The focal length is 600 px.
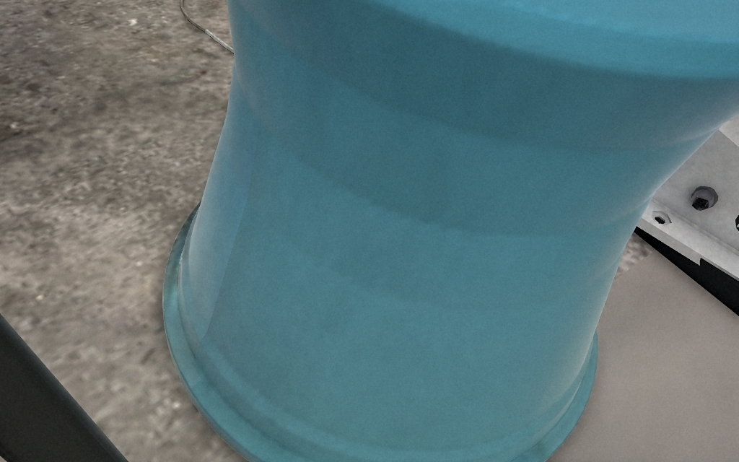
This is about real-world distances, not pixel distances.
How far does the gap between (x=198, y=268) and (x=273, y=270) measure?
7.6 cm

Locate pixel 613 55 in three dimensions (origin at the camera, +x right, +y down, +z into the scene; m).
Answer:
(0.056, -0.040, 0.137)

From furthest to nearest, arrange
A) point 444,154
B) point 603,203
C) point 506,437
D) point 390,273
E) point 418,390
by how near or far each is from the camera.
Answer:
1. point 506,437
2. point 418,390
3. point 390,273
4. point 603,203
5. point 444,154

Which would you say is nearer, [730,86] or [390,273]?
[730,86]

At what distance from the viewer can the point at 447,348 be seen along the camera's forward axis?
0.248 m

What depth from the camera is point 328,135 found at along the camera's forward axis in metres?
0.196

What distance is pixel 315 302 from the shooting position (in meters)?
0.248

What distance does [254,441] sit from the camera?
0.989ft

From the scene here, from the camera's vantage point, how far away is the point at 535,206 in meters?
0.196

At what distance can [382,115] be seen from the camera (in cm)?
17.7

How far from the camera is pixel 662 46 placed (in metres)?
0.137

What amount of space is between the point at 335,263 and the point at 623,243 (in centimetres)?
12.4

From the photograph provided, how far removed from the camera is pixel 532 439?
1.040 ft

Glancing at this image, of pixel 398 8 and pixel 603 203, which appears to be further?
pixel 603 203

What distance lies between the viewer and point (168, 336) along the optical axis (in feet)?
1.097

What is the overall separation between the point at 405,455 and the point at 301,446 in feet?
0.168

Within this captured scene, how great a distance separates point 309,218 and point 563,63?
11.8cm

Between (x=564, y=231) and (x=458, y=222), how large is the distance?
0.133 ft

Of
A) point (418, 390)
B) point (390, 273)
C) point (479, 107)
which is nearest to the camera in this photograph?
point (479, 107)

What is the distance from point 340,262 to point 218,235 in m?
0.081

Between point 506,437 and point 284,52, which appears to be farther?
point 506,437

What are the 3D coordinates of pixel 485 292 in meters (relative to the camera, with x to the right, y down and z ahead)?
(0.044, 0.024, 0.230)

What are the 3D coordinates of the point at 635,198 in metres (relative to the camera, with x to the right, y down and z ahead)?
(0.095, -0.012, 0.215)
